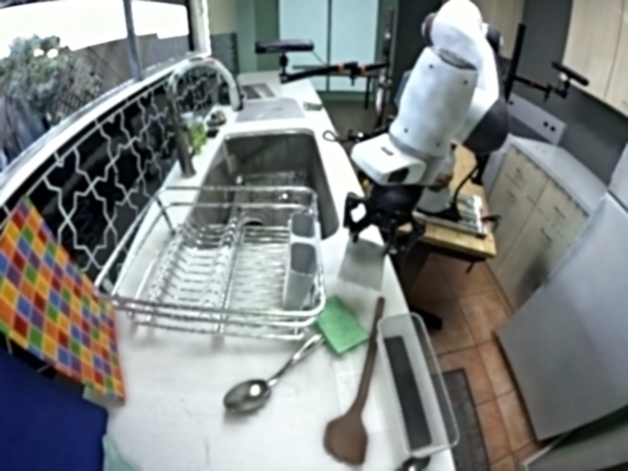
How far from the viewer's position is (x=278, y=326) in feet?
1.246

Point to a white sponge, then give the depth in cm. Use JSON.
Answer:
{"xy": [357, 269], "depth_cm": 43.6}

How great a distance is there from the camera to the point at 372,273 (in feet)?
1.431

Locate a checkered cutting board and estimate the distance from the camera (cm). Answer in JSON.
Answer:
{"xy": [34, 297], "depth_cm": 21.9}

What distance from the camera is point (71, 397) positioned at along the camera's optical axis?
0.795 ft

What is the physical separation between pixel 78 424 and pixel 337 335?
47.1 cm

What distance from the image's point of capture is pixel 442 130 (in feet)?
0.926

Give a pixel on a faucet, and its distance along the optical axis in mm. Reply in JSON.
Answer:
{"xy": [233, 85], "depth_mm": 678}

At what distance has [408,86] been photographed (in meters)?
0.284

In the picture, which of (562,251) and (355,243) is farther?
(562,251)

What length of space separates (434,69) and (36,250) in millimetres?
585

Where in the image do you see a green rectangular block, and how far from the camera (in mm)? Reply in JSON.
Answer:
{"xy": [334, 329], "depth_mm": 451}

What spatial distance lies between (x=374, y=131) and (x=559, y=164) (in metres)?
1.420

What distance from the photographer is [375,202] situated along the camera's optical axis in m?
0.406

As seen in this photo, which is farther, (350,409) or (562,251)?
(562,251)

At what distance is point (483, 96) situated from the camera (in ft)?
1.014

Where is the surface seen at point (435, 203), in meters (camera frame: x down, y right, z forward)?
(-0.120, 0.455, 0.949)

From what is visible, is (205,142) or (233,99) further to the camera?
(205,142)

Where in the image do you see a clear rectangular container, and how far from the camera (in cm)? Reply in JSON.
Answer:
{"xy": [431, 415], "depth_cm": 33.9}

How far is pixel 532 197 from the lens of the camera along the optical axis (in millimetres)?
1226

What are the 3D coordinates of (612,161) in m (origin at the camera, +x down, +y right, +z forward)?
(-0.470, 1.896, 0.922)

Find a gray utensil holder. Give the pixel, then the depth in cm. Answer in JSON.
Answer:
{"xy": [307, 260], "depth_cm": 47.4}

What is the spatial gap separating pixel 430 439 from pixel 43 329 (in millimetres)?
578
